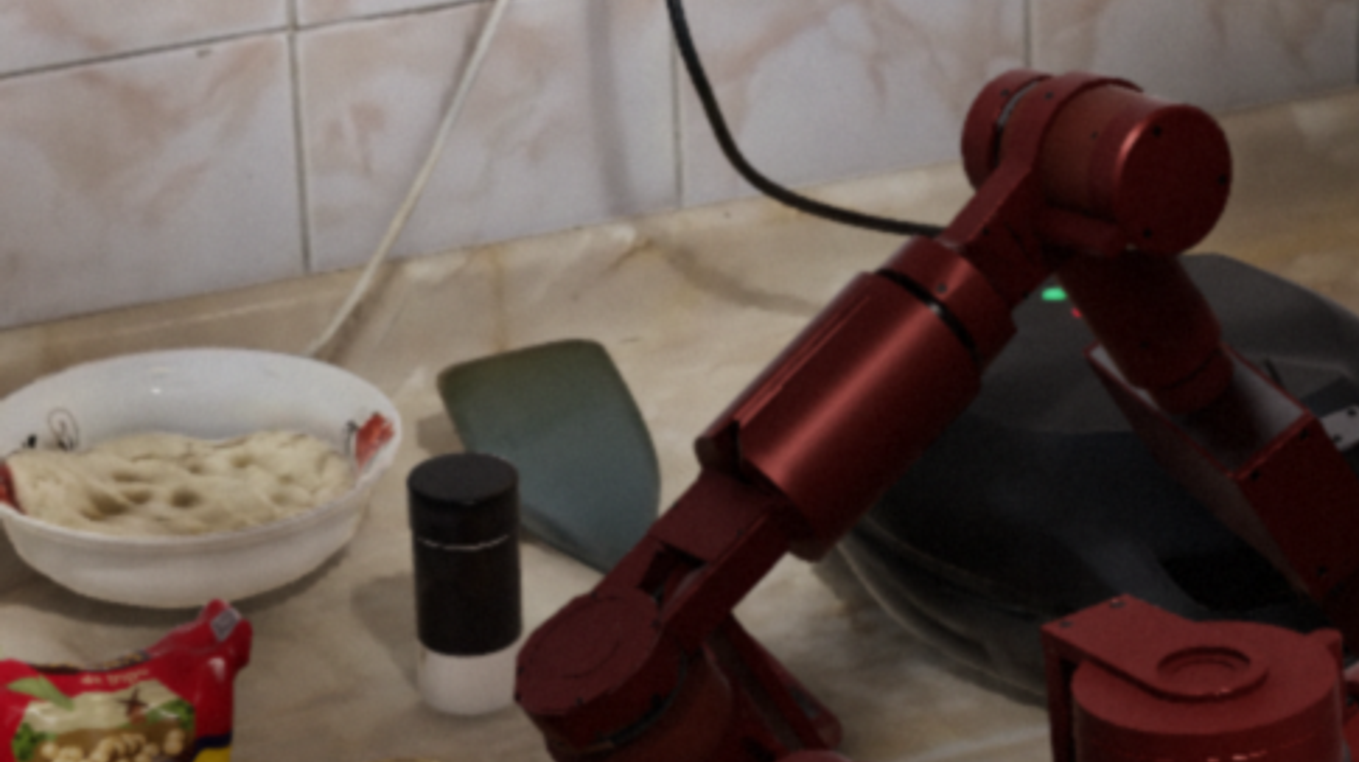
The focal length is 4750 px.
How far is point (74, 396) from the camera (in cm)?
229.5
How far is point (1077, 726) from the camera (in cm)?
148.4
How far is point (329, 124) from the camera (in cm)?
239.5
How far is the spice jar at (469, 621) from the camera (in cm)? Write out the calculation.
Actual size ≈ 4.8 cm
Endpoints: (415, 624), (523, 620)
Apparent size = √((523 − 415)² + (624 − 620)²) = 108 px
Distance = focal length × actual size / apparent size = 4750 × 4.8 / 108 = 211.1 cm
